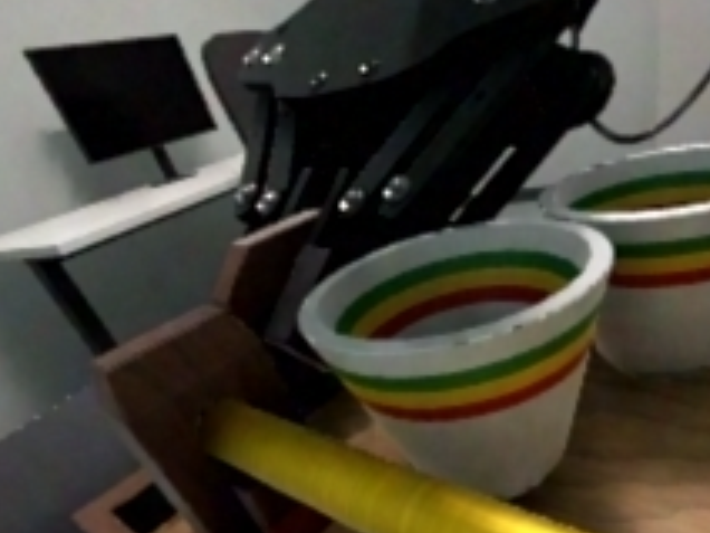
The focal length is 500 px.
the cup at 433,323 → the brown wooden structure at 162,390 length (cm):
4
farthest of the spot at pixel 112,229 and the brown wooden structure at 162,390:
spot at pixel 112,229
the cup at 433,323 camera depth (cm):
8
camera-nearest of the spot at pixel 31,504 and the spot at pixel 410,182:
spot at pixel 410,182
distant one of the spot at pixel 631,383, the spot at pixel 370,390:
spot at pixel 631,383
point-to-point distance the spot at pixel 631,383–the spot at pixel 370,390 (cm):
5
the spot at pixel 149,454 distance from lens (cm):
6
